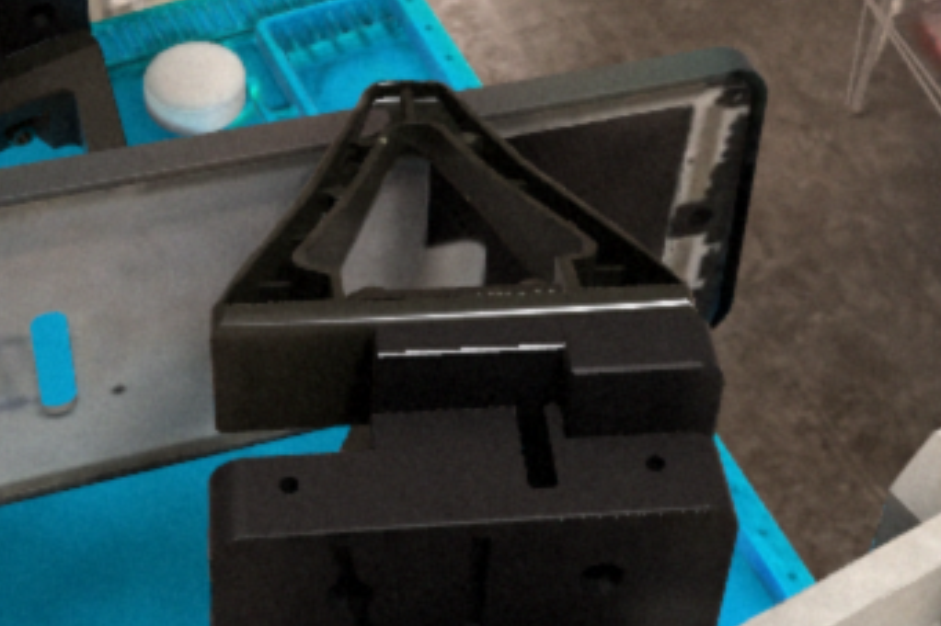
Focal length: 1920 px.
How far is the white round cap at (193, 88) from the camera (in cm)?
60.2
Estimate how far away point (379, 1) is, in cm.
65.9
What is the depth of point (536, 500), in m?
0.230
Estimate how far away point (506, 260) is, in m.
0.337
